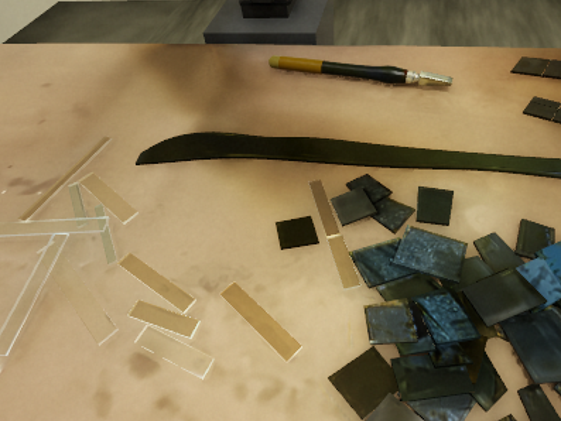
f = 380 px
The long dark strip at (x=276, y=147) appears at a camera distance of 30.7 centimetres.
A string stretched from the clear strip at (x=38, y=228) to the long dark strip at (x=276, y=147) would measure 18.6 centimetres.
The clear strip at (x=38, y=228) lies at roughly 28.1 centimetres from the camera.
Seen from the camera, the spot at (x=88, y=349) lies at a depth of 22.0 centimetres.
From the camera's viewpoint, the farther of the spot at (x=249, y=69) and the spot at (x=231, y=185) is the spot at (x=249, y=69).
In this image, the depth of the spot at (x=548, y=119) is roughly 29.1 centimetres.
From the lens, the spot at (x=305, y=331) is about 21.1 centimetres away.
